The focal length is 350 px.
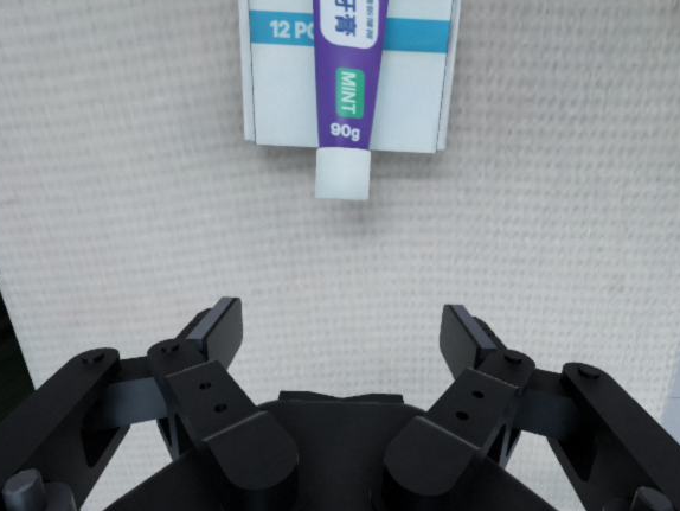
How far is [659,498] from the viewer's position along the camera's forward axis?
0.06 m

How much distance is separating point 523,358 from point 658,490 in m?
0.04

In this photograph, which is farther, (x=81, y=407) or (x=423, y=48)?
(x=423, y=48)

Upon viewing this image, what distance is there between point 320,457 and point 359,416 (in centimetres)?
1.4

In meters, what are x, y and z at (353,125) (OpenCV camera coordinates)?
(0.008, -0.075, 0.199)

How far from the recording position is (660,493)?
0.199ft

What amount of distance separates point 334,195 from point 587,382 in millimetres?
149

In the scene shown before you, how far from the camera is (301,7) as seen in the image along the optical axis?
0.21m

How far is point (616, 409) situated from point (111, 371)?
0.419 ft

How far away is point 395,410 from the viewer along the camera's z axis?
0.264 feet

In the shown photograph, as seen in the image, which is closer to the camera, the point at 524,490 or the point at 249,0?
the point at 524,490

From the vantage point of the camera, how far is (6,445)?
0.221 ft

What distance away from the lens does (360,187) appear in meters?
0.21

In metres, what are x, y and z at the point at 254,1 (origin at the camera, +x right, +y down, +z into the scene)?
(-0.052, -0.153, 0.209)

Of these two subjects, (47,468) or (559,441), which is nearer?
(47,468)

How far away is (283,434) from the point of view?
62 millimetres

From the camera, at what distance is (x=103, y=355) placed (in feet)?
0.31

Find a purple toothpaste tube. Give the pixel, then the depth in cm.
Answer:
[361, 10], 19.5 cm
